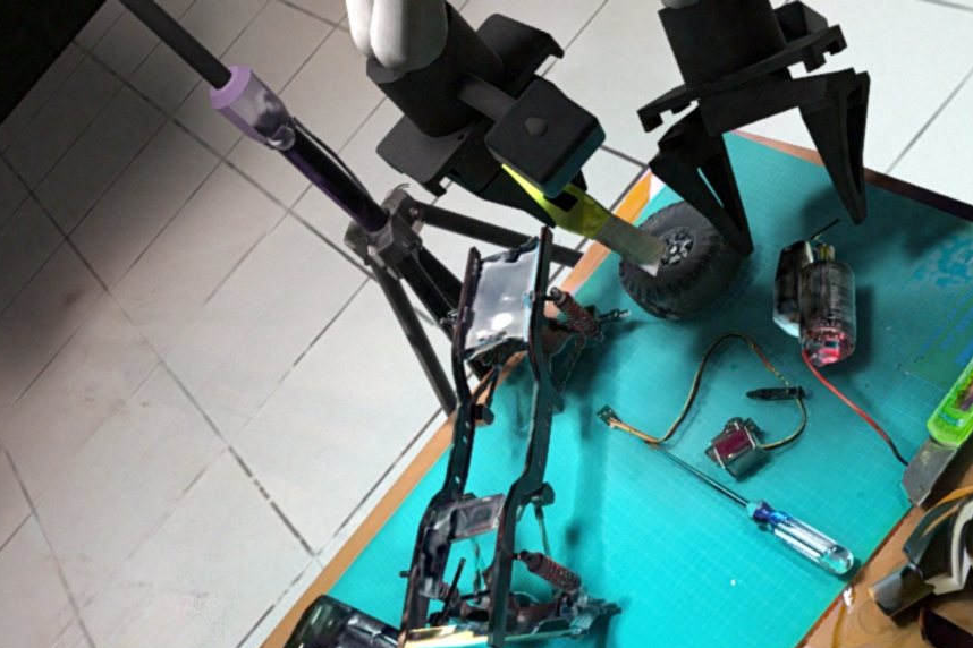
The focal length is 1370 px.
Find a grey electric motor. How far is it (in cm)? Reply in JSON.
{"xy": [809, 310], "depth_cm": 73.7}
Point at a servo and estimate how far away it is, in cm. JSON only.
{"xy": [737, 453], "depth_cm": 73.6}
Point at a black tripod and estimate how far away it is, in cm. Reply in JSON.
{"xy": [397, 248], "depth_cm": 101.7}
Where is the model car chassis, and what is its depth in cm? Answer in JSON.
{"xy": [484, 326], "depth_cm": 85.3}
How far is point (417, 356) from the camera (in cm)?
116.9
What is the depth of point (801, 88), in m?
0.701
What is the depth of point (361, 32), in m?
0.700
